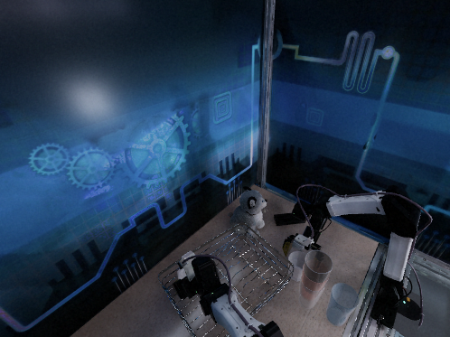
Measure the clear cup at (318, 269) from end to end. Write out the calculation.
Real size ≈ 9.6 cm
Edge pixels: (318, 250), (318, 282)
Size in pixels = 282 − 250 = 32 px
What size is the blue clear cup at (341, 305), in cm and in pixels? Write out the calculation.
Real size ≈ 14.3 cm
Edge pixels: (337, 325), (347, 284)
Size in pixels = √((347 − 337)² + (325 − 284)²) = 42 px
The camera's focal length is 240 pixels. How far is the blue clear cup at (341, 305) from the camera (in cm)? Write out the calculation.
Distance from the camera = focal length × real size / size in pixels = 240 × 14.3 / 42 = 81.7 cm
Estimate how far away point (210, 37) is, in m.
0.830
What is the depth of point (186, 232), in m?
1.099
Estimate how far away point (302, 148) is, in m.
1.202
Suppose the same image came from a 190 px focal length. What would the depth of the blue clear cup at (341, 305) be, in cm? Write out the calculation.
Distance from the camera = focal length × real size / size in pixels = 190 × 14.3 / 42 = 64.7 cm
